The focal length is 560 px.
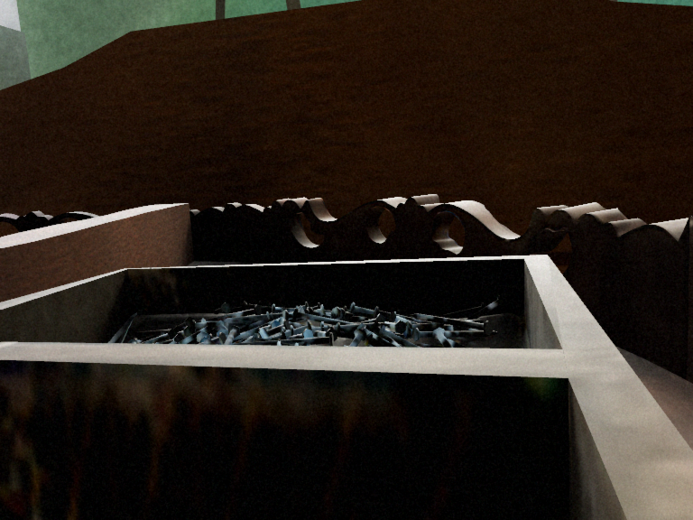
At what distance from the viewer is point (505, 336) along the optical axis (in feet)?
0.49

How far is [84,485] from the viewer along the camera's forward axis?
0.323 ft

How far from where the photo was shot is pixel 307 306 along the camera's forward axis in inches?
6.50

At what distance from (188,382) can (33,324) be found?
3.47 inches

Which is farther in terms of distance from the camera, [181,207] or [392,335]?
[181,207]

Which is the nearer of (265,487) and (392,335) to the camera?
(265,487)

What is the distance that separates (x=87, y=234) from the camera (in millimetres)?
498

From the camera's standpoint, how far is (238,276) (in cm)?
18.5

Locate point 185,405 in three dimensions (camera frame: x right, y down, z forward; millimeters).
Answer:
(-26, 23, 91)

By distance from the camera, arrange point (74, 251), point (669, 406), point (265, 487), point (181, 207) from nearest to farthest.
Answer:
point (265, 487)
point (669, 406)
point (74, 251)
point (181, 207)

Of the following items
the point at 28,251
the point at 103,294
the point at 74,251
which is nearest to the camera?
the point at 103,294

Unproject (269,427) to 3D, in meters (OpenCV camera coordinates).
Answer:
(-0.012, 0.026, 0.087)

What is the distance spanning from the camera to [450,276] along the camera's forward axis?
16.8cm

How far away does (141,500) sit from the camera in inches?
3.77

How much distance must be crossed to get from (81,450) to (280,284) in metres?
0.09

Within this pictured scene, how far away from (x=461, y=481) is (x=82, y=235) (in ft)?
1.57

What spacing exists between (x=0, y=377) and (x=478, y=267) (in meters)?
0.12

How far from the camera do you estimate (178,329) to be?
0.17m

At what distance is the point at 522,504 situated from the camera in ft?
0.26

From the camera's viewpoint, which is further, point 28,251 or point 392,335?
point 28,251

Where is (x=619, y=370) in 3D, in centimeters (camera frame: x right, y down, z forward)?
(3.6, 1.5, 7.5)

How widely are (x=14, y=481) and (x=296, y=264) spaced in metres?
0.10
